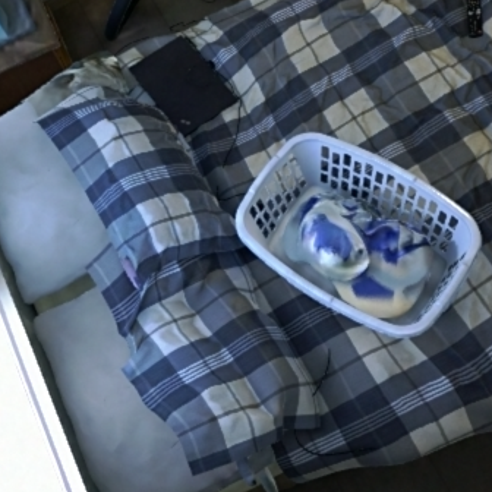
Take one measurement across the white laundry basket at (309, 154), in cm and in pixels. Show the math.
True size ≈ 60.1 cm
Edge pixels: (260, 172), (456, 294)
Size in pixels = √((456 − 260)² + (294 − 172)²) = 231 px
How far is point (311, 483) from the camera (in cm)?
279.1
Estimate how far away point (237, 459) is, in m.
2.077
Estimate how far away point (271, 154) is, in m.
2.611
